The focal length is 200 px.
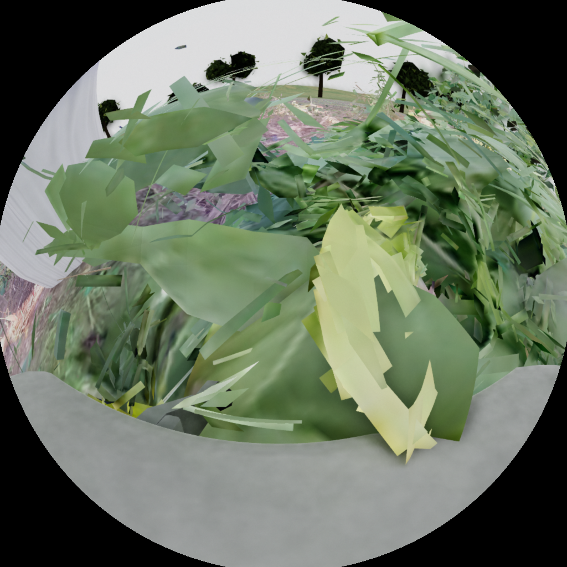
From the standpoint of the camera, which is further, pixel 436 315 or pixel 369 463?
pixel 436 315

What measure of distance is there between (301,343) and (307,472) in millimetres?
50

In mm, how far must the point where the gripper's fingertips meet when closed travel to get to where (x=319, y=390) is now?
39

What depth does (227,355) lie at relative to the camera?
3.54 inches

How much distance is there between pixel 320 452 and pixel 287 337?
0.173 feet

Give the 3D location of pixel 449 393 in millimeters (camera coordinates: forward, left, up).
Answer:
(28, -36, -24)

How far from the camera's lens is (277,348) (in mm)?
77

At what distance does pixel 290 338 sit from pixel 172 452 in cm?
6.0

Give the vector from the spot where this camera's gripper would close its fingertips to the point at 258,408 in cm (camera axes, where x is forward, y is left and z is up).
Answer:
(-2.6, 0.8, 1.1)

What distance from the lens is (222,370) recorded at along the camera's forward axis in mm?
82

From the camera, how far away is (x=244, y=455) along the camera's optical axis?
0.027 m

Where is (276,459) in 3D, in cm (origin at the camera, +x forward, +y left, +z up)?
(2.6, 0.1, -3.2)

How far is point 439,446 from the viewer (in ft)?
0.067

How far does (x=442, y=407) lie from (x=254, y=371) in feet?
0.212

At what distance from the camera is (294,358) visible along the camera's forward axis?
6.8 centimetres

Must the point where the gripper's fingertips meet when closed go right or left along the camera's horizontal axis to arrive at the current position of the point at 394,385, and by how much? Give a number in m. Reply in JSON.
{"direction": "right", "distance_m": 0.027}

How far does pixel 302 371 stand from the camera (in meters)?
0.060

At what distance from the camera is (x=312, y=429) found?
40 millimetres

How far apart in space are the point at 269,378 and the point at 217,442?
36mm

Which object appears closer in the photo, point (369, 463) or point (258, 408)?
point (369, 463)

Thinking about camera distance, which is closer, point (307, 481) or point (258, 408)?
point (307, 481)

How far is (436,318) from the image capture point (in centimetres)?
4.3

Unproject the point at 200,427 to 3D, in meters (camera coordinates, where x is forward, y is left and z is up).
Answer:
(0.055, 0.031, -0.053)
